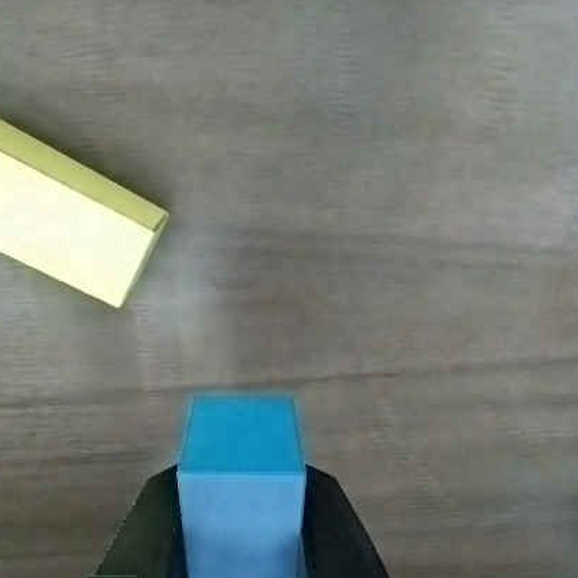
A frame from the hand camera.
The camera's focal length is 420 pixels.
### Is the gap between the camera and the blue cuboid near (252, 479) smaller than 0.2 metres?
Yes.

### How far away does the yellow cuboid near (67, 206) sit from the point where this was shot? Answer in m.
0.117 metres.

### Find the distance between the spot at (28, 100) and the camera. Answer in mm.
132 millimetres.

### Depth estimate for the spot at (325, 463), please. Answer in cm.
19.8 centimetres.

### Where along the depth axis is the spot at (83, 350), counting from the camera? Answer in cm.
16.4 centimetres.

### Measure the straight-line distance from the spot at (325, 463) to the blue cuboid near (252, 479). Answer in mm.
121 millimetres.

